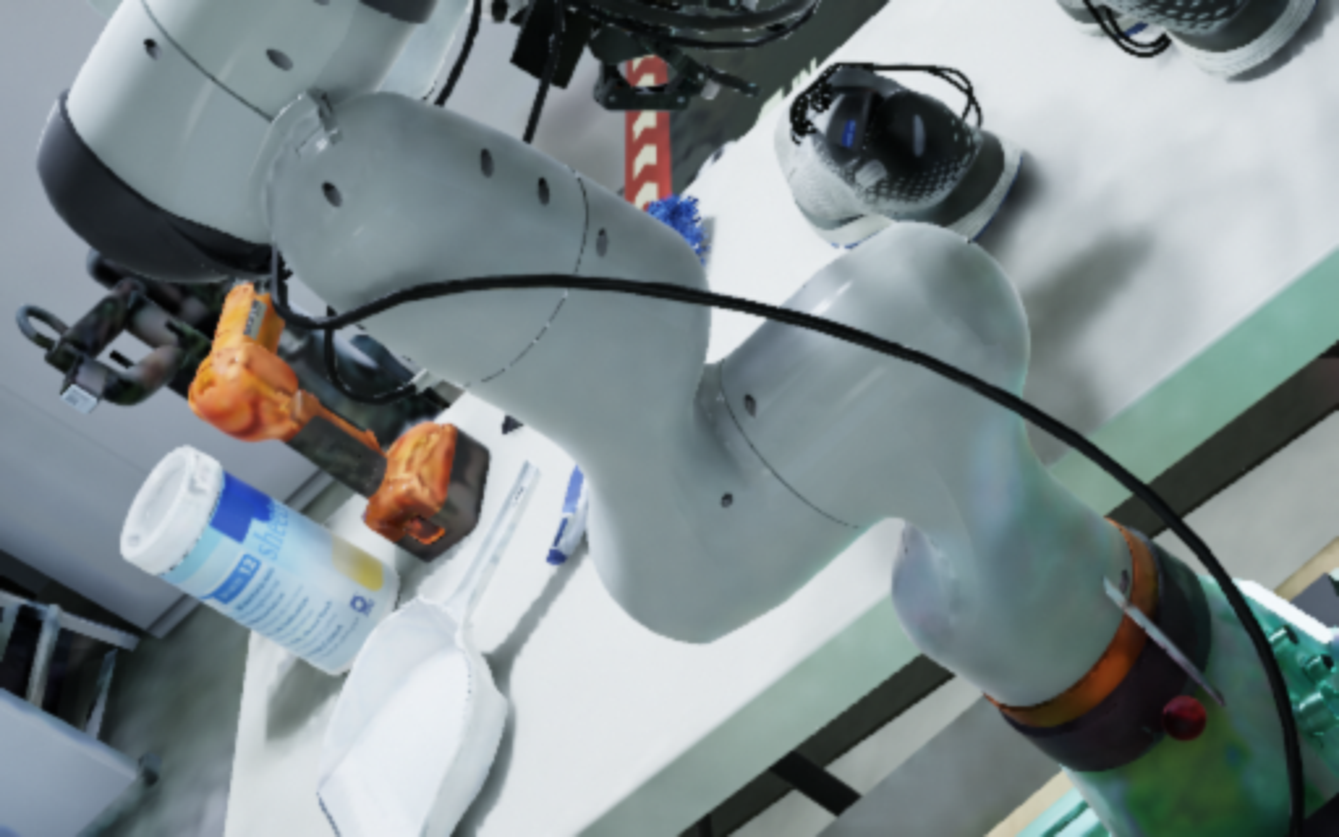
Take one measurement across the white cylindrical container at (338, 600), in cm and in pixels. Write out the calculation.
Real span ≈ 10.3 cm
Opposite edges: (254, 632), (317, 523)
Span in the image = √((317 - 254)² + (632 - 523)²) = 126 px
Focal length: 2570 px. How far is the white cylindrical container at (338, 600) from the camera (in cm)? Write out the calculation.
Depth = focal length · real span / span in the image = 2570 · 10.3 / 126 = 210.1 cm
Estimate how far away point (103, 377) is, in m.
2.11
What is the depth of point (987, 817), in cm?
181.1
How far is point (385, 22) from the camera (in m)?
1.09
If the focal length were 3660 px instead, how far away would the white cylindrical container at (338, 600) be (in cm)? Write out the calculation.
Depth = focal length · real span / span in the image = 3660 · 10.3 / 126 = 299.2 cm
